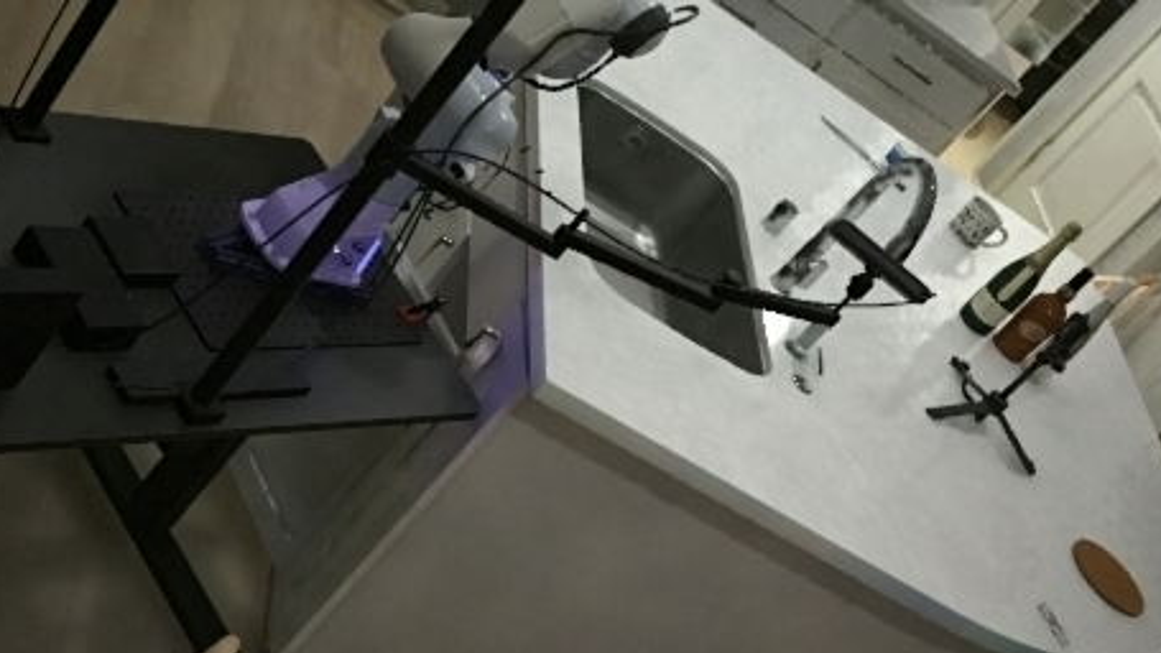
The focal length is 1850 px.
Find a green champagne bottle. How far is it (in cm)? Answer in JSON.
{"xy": [976, 309], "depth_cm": 400.6}
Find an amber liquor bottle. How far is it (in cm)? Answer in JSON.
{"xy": [1037, 332], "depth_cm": 399.7}
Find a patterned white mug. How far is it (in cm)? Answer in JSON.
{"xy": [976, 223], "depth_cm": 435.9}
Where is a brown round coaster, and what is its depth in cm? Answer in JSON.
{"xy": [1103, 562], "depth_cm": 358.6}
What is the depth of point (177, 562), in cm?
324.4
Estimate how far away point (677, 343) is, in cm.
308.9
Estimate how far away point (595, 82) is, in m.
3.654
